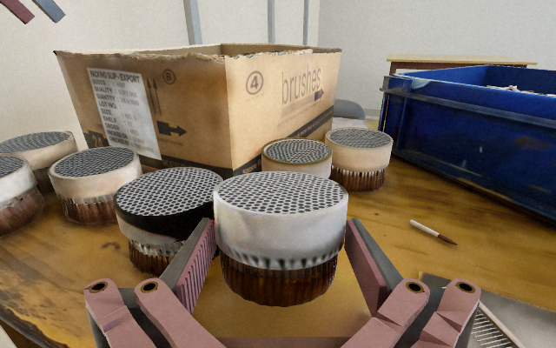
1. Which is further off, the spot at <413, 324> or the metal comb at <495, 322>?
the metal comb at <495, 322>
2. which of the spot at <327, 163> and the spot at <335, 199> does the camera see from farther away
the spot at <327, 163>
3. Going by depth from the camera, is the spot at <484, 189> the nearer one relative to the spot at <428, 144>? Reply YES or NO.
YES
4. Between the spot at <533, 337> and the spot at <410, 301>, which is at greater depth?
the spot at <533, 337>
